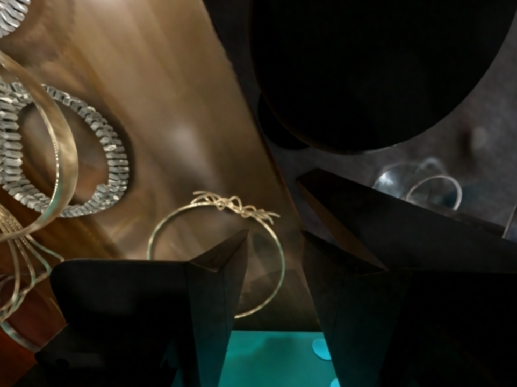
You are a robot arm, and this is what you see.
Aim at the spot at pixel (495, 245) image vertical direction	down
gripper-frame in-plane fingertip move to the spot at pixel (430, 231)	right by 26.8 cm / down by 7.9 cm
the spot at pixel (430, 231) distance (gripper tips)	33.0 cm
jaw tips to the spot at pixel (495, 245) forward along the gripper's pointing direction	11.3 cm
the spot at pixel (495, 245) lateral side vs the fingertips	right
